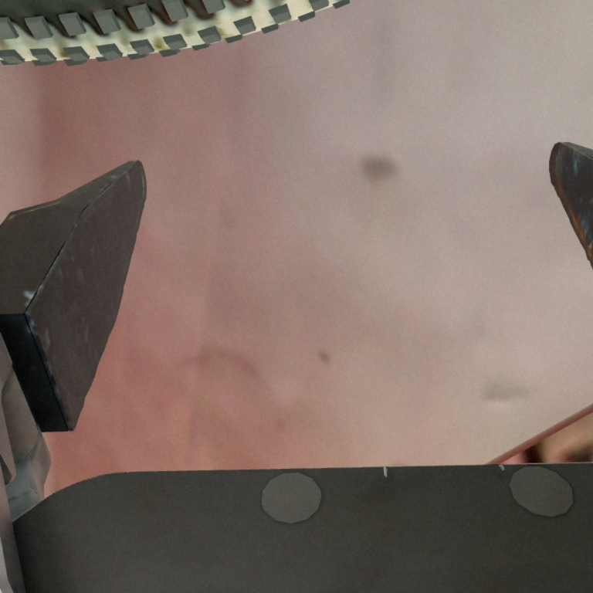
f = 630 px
Q1. Estimate how far from the lens pixel (552, 446) is.
A1. 27.7 centimetres

Q2. Is it more than 3 centimetres from the camera to pixel (333, 489)? Yes or no?
A2. yes

Q3. I want the one farther from the camera, pixel (150, 13) or pixel (60, 345).
A3. pixel (150, 13)

Q4. what is distance of pixel (44, 315) to the camera
A4. 7.7 centimetres

